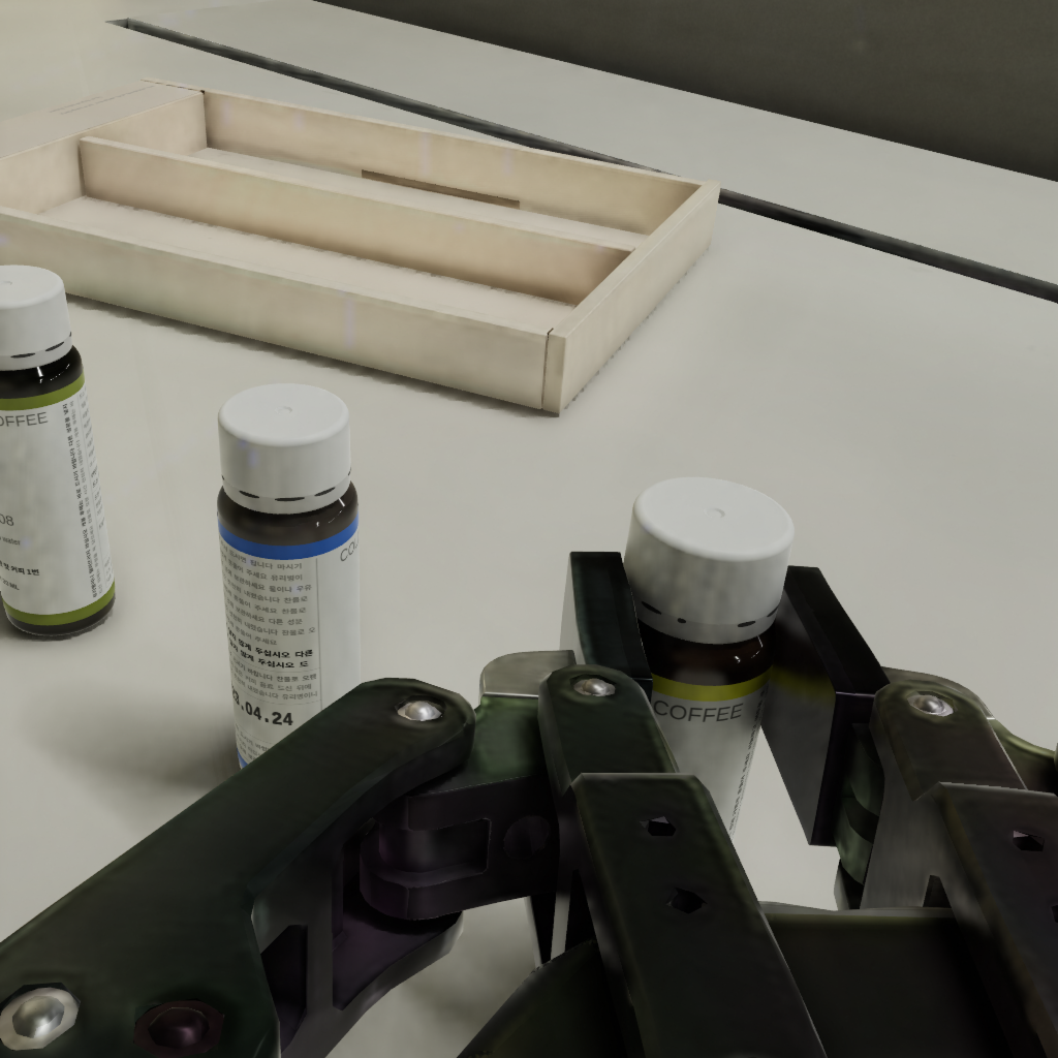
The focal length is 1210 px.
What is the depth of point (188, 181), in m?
0.487
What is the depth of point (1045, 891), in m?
0.094
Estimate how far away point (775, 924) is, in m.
0.098
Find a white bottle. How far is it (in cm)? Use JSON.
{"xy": [281, 636], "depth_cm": 20.9}
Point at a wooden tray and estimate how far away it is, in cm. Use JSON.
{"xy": [128, 213], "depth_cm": 49.8}
